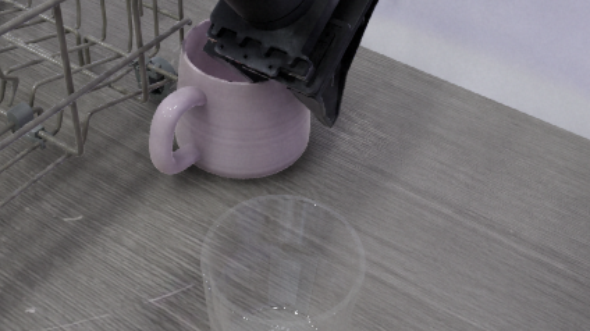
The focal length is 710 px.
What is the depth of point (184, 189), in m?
0.511
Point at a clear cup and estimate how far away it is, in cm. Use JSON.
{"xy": [304, 295], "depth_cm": 41.9}
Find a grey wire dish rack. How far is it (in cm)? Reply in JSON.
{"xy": [21, 121], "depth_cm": 48.4}
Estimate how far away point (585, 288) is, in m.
0.468
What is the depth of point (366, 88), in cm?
62.4
